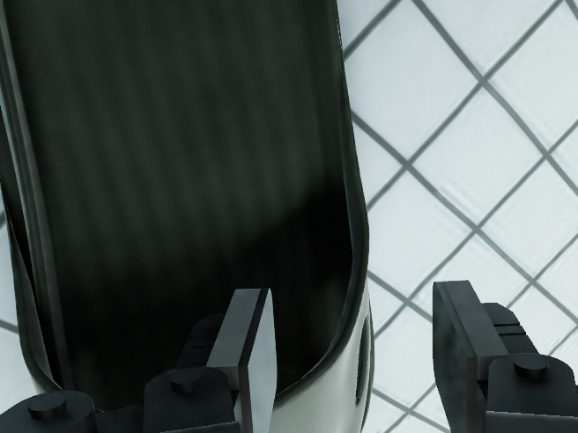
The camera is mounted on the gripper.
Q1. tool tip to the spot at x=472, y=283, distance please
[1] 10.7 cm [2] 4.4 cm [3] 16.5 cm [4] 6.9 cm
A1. [3]

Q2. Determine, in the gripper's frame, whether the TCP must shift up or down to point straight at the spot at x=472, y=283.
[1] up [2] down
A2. [2]

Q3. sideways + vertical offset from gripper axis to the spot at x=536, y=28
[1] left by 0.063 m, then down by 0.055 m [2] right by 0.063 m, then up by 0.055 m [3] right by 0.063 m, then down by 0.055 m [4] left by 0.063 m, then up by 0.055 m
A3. [2]

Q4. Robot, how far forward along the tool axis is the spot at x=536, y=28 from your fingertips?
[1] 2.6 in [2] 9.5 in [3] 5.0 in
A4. [3]

